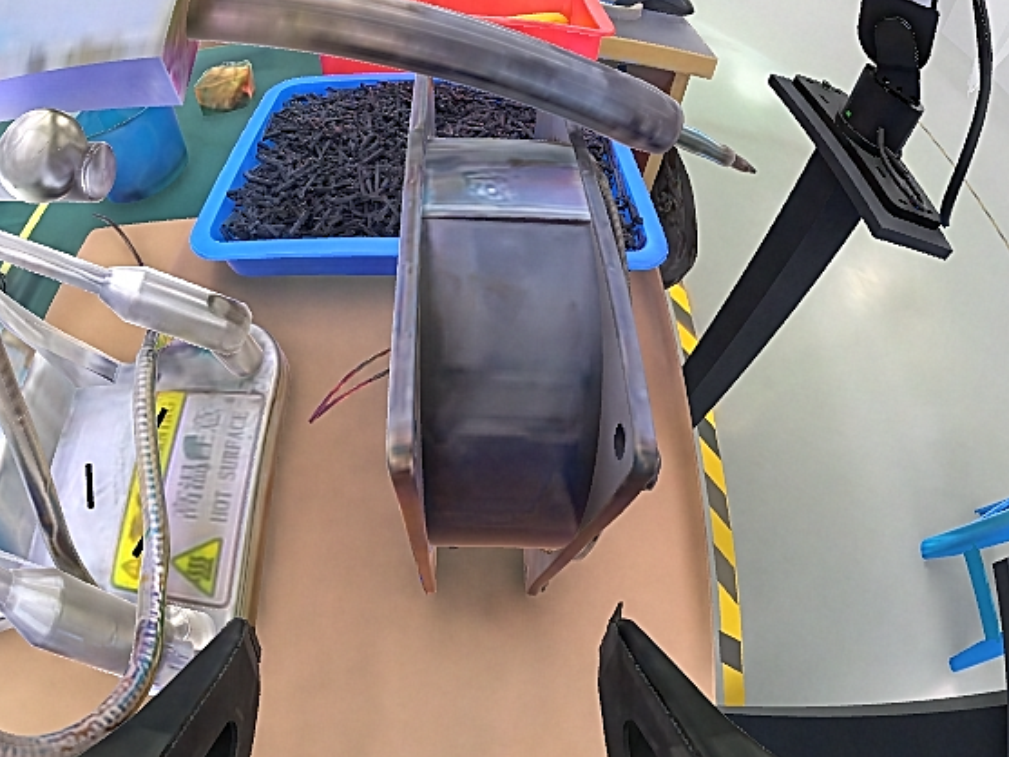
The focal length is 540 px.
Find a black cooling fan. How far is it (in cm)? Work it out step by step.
Location: (573, 424)
Endpoints: (391, 333), (637, 337)
Apparent size = sqrt((637 - 391)**2 + (337 - 333)**2) = 246 px
Real size ~ 3.8 cm
Distance = focal length * real size / apparent size = 540 * 3.8 / 246 = 8.3 cm
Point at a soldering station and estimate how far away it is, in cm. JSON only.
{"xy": [124, 51], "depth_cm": 5.3}
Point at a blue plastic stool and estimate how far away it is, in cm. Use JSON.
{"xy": [997, 518], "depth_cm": 68.3}
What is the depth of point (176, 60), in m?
0.06
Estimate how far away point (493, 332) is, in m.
0.09
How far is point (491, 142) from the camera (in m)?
0.10
